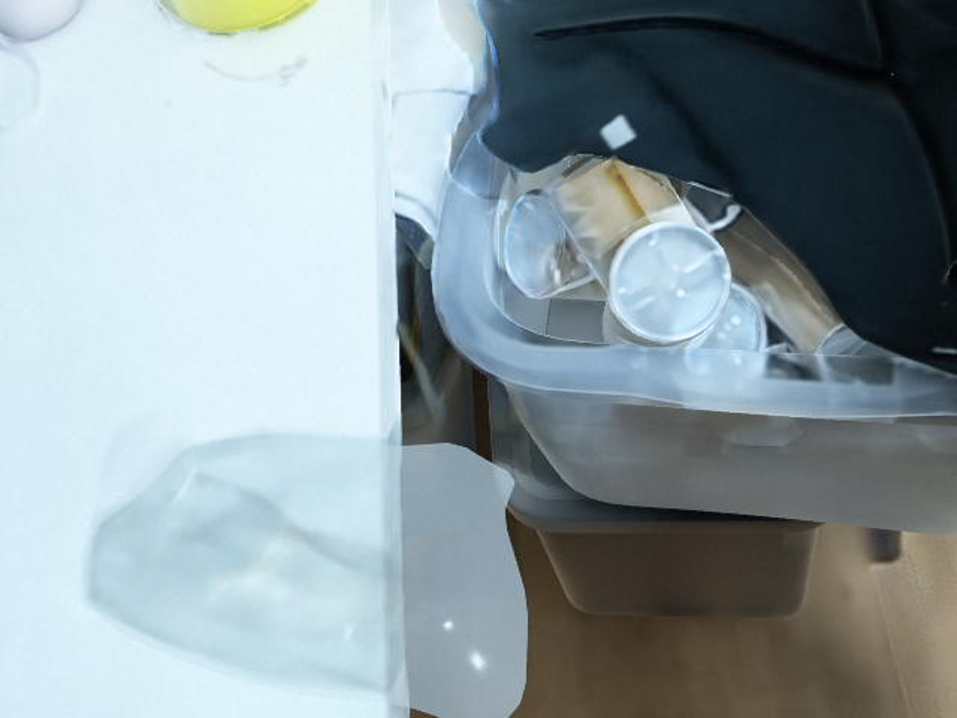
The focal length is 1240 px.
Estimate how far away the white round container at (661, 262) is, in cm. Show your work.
Actual span ≈ 6.5 cm
Edge pixels: (658, 349), (679, 221)
Apparent span = √((679 - 658)² + (349 - 221)²) = 130 px
Distance from the camera = focal length · actual span / apparent span = 1240 · 6.5 / 130 = 62.0 cm
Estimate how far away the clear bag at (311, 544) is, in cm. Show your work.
Actual span ≈ 11.5 cm
Edge pixels: (304, 693), (317, 437)
Apparent span = √((317 - 304)² + (693 - 437)²) = 256 px
Distance from the camera = focal length · actual span / apparent span = 1240 · 11.5 / 256 = 55.7 cm
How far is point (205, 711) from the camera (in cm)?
50.9
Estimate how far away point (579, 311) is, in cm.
73.1
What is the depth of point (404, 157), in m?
0.704
